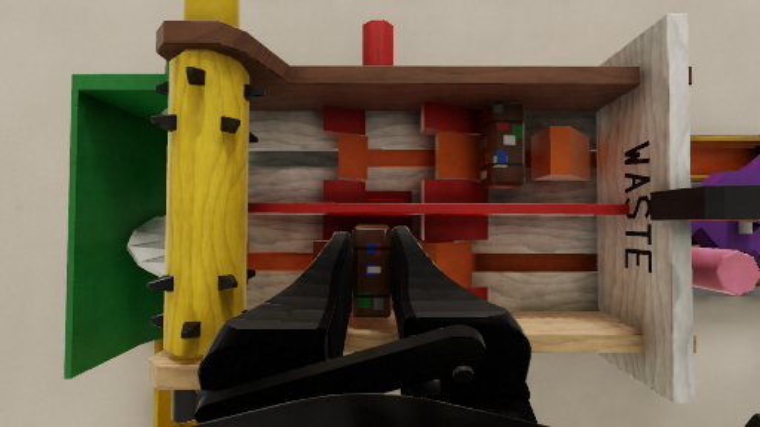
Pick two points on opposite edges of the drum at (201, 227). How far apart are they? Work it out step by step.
True size: about 9.0 cm
Edges: (195, 356), (210, 51)
Size in the image = sqrt((210 - 195)^2 + (356 - 51)^2) = 305 px
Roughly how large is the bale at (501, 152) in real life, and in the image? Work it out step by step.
True size: about 3.7 cm
Edges: (501, 100), (501, 188)
Size in the image = 188 - 100 = 88 px
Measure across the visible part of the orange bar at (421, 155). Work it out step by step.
True size: about 6.4 cm
Edges: (338, 155), (480, 155)
Size in the image = 480 - 338 = 142 px
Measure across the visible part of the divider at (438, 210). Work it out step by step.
True size: about 2.6 cm
Edges: (438, 179), (438, 239)
Size in the image = 239 - 179 = 60 px
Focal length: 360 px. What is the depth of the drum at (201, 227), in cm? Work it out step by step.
Depth = focal length * true size / size in the image = 360 * 9.0 / 305 = 10.6 cm
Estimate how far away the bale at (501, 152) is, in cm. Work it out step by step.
Depth = focal length * true size / size in the image = 360 * 3.7 / 88 = 15.1 cm
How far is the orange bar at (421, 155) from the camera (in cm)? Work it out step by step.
Depth = focal length * true size / size in the image = 360 * 6.4 / 142 = 16.2 cm
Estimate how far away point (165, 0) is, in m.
0.26
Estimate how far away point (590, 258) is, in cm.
17.0
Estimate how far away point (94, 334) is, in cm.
16.4
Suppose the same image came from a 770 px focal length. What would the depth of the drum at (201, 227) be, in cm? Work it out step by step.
Depth = focal length * true size / size in the image = 770 * 9.0 / 305 = 22.7 cm
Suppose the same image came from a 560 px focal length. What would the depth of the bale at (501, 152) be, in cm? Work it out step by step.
Depth = focal length * true size / size in the image = 560 * 3.7 / 88 = 23.5 cm
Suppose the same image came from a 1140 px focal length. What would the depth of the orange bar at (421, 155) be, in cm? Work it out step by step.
Depth = focal length * true size / size in the image = 1140 * 6.4 / 142 = 51.4 cm
